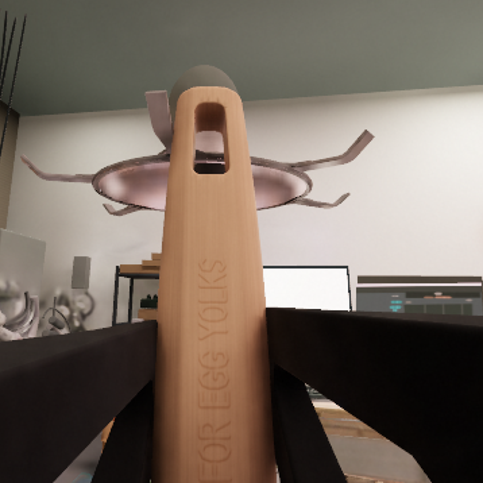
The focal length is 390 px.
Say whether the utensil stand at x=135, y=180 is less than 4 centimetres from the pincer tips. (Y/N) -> N
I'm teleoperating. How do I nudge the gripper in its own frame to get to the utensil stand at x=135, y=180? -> left: 2.9 centimetres; up: 3.1 centimetres; forward: 7.8 centimetres
